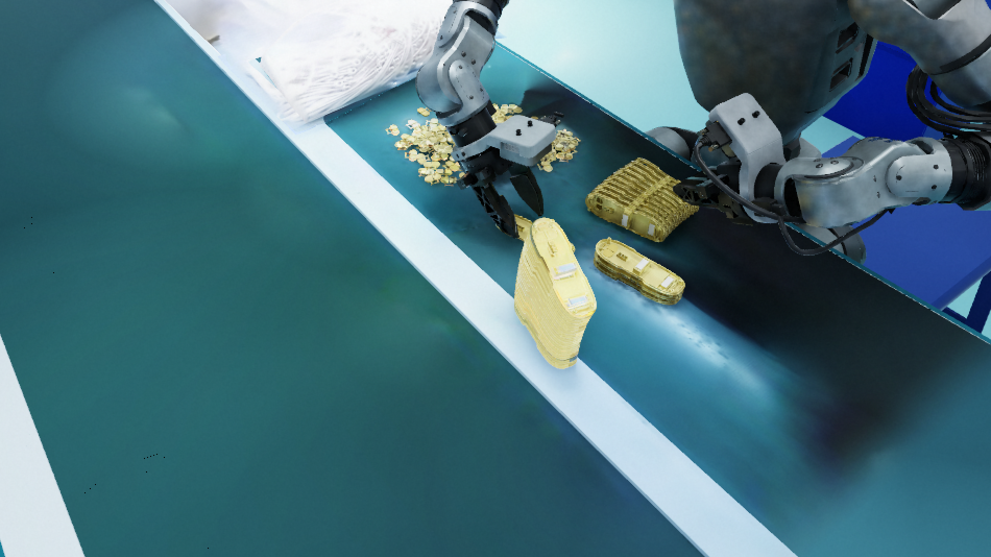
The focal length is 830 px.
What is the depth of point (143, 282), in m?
0.912
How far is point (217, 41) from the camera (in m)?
1.300
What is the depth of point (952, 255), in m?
1.283
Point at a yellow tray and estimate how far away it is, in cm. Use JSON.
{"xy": [631, 216], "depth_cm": 91.8}
